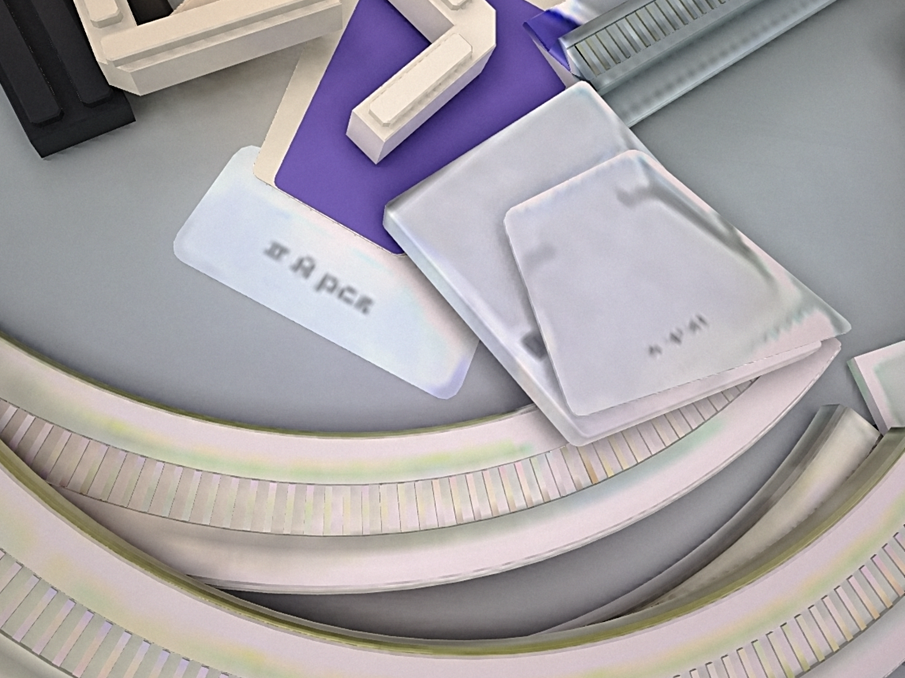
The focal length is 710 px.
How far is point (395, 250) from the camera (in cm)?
12.8
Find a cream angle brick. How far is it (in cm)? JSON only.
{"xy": [167, 45], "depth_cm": 11.1}
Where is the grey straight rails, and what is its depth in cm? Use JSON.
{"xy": [673, 42], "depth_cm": 14.1}
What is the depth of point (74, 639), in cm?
9.4
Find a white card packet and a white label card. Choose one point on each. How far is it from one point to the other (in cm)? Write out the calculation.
White card packet: at (660, 277), depth ≈ 12.0 cm
White label card: at (333, 299), depth ≈ 12.4 cm
Gap across the image ≈ 5.6 cm
Depth gap = 12.4 − 12.0 = 0.4 cm
Straight-line distance = √(gap across the image² + depth gap²) = √(5.6² + 0.4²) = 5.6 cm
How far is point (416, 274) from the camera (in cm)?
12.8
